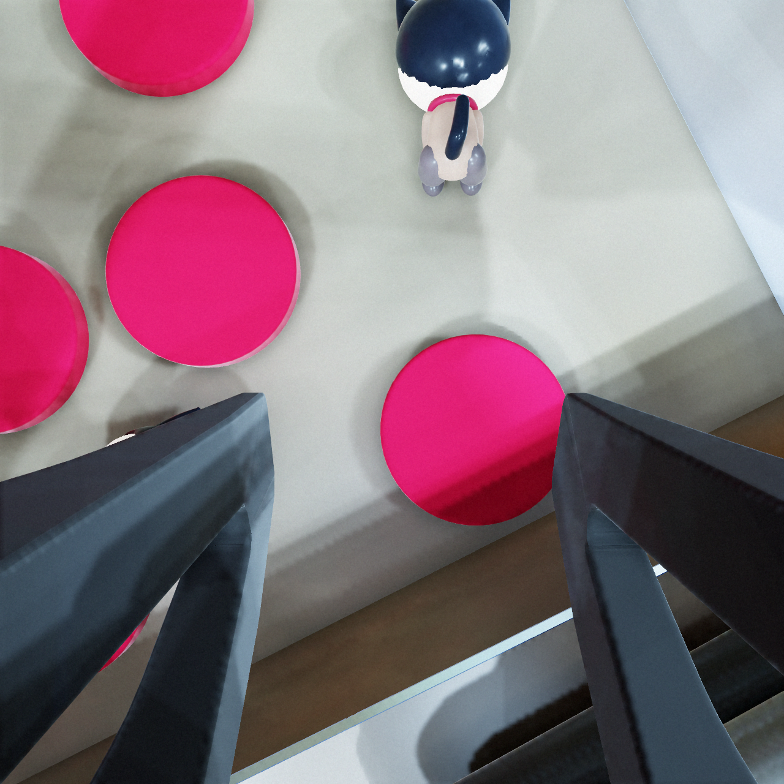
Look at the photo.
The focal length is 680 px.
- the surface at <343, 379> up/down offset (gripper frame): 33 mm down.
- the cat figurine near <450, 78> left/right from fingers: 10 mm right.
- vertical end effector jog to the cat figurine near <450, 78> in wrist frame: 32 mm up.
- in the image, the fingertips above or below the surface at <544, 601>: Above.
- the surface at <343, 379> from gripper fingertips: 84 mm.
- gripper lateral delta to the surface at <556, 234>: 38 mm right.
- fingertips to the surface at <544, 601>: 57 mm.
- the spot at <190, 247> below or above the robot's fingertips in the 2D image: Above.
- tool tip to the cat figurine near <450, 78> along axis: 92 mm.
